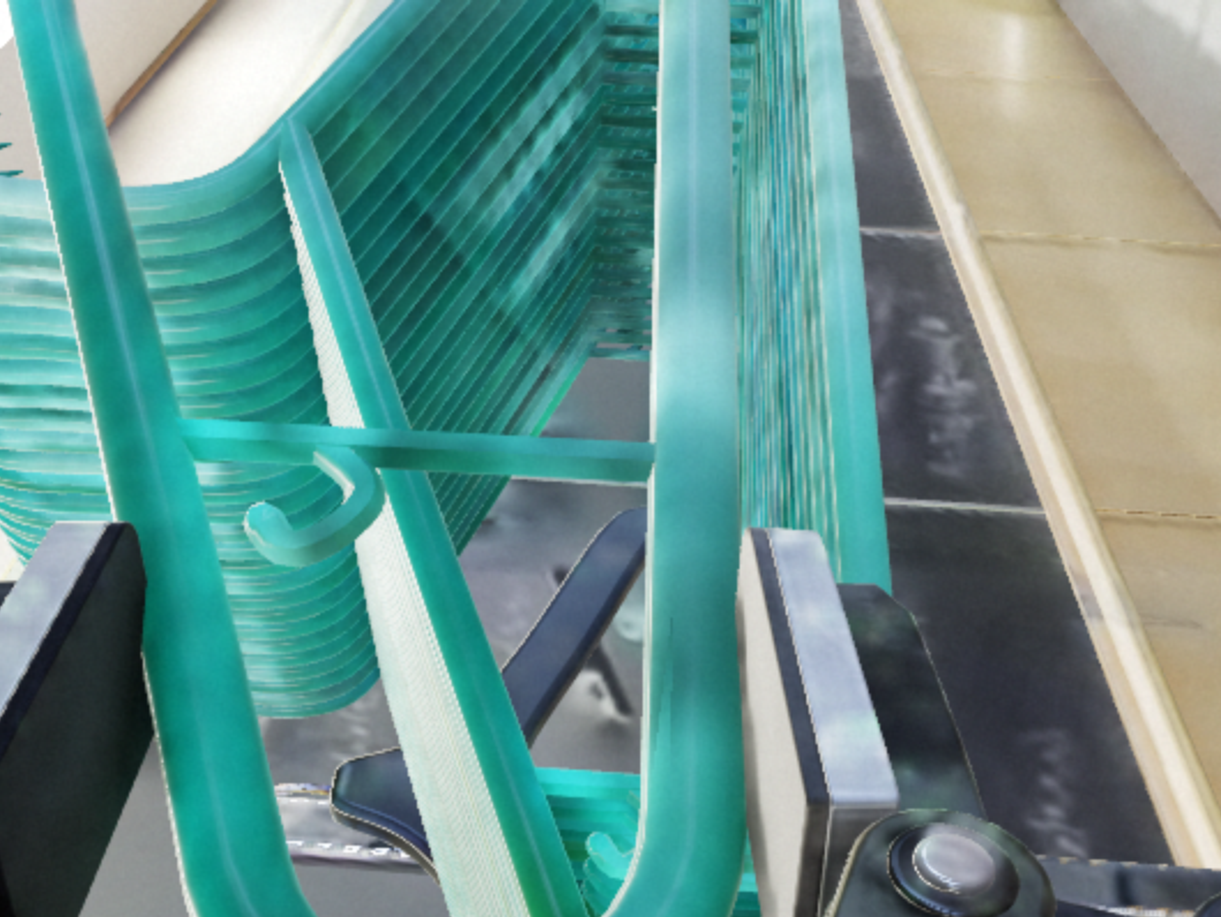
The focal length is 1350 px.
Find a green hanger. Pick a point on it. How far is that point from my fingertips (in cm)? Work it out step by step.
Where the fingertips would meet: pixel (443, 583), depth ≈ 12.8 cm
Green hanger: pixel (220, 842), depth ≈ 10.9 cm
Forward = object depth − fingertip depth = 10.9 − 12.8 = -1.9 cm
Right of the fingertips ≈ -1.6 cm
Down from the fingertips ≈ 1.9 cm
Straight-line distance = √(forward² + right² + down²) = √((-1.9)² + (-1.6)² + 1.9²) = 3.1 cm
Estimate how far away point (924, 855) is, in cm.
8.0
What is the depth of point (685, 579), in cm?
12.4
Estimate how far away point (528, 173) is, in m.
0.423
